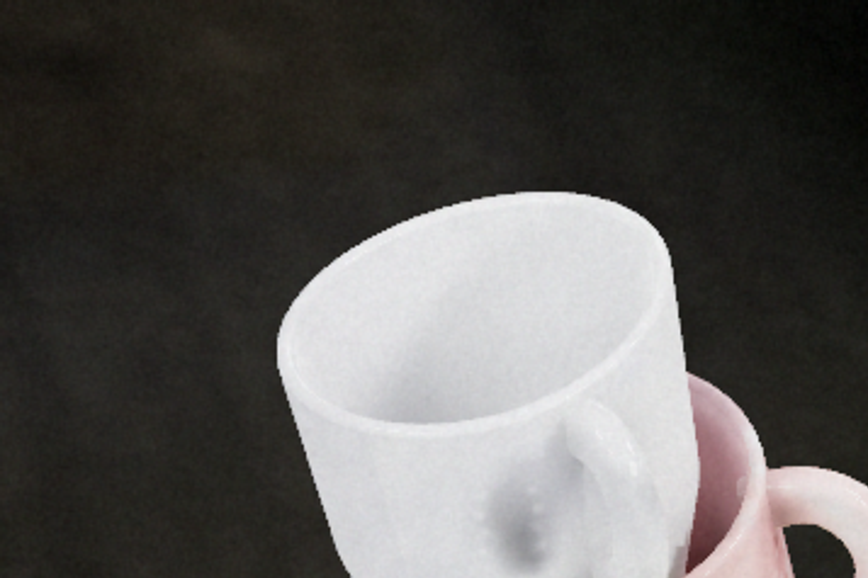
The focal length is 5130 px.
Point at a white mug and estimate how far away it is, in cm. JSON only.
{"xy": [468, 394], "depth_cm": 85.3}
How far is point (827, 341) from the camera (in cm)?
266.0
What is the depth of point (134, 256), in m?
2.625
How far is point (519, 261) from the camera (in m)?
0.843
